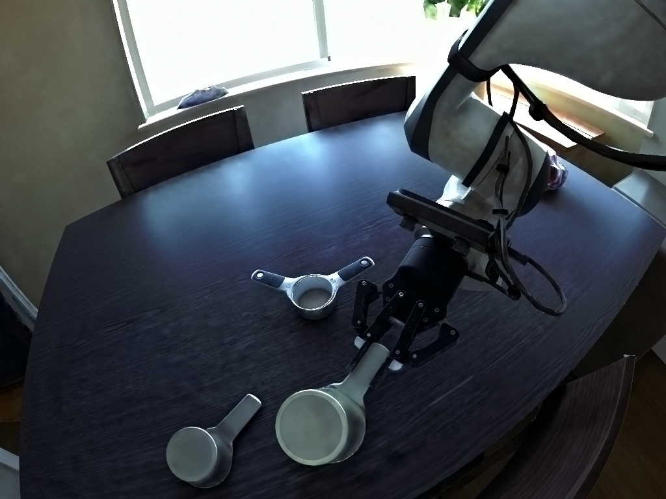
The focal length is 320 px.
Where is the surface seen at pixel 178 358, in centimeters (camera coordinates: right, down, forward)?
(-22.2, 15.7, 40.4)

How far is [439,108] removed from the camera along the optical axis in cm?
28.0

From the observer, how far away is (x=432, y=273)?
1.085 ft

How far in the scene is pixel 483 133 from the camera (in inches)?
11.25

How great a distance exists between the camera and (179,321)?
0.454 meters

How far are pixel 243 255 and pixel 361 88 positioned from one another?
0.747 metres

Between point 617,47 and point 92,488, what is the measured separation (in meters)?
0.647

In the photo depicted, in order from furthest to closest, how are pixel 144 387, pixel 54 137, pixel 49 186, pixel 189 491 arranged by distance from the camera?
1. pixel 49 186
2. pixel 54 137
3. pixel 144 387
4. pixel 189 491

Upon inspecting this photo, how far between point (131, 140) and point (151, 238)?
30.95 inches

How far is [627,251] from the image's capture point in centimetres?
46.2

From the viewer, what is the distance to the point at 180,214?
682 mm

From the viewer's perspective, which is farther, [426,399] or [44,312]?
[44,312]

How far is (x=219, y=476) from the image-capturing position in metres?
0.272

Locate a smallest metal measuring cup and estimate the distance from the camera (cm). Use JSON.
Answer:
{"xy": [319, 287], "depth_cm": 47.6}

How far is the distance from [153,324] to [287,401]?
292mm

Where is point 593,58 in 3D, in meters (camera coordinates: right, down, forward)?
(0.151, -0.110, 0.117)

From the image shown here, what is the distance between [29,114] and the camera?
78.5cm

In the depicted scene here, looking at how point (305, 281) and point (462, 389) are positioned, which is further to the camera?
point (305, 281)
